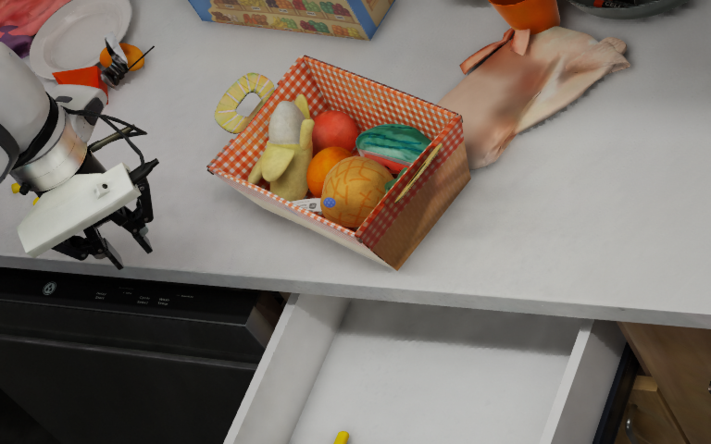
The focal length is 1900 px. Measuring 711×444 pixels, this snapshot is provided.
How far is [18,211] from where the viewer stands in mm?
2411

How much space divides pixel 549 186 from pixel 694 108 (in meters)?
0.18

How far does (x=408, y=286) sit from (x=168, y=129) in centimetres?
48.2

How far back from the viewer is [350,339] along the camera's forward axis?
7.425 ft

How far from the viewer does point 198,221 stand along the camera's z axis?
2257mm

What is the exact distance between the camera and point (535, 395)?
2.10 metres

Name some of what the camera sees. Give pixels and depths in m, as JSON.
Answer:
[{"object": "fruit box", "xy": [409, 206], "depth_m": 2.039}, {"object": "pink cloth", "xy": [516, 86], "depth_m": 2.153}]

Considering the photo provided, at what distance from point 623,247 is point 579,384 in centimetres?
15.1

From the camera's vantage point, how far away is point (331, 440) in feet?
7.15

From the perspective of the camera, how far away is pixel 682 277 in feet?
6.25

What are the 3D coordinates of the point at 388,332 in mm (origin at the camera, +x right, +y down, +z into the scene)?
(39, 131, 2245)

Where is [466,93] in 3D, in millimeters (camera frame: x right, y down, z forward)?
(127, -147, 2178)

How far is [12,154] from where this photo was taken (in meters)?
1.92

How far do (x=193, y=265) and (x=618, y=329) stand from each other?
0.51 metres

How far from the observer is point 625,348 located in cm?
206.9

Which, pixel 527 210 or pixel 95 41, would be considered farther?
pixel 95 41

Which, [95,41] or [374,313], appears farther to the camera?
[95,41]

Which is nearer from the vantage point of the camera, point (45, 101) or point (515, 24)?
point (45, 101)
